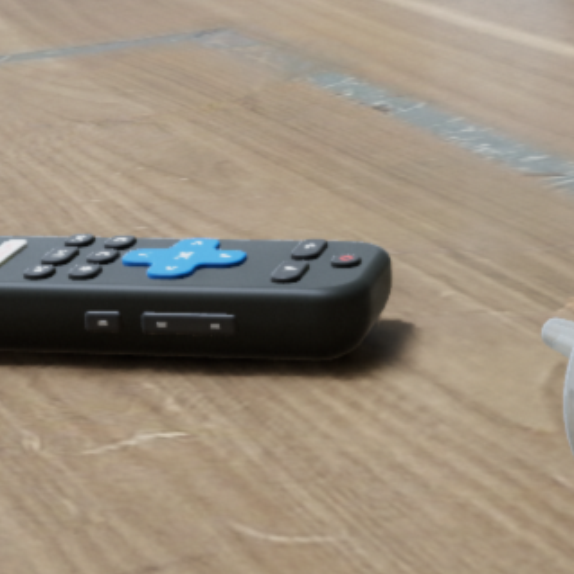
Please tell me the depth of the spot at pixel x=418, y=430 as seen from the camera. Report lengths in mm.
That's 386 mm.
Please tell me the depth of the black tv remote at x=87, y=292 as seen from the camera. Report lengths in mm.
That's 428 mm.
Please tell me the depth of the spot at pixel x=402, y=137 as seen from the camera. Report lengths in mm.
That's 629 mm.
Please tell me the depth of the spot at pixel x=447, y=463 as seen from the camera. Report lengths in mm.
That's 369 mm.
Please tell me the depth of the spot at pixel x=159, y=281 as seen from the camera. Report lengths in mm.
That's 428 mm.
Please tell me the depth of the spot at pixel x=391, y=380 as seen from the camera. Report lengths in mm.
That's 414 mm.
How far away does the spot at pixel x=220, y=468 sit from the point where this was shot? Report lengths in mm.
Around 374 mm.
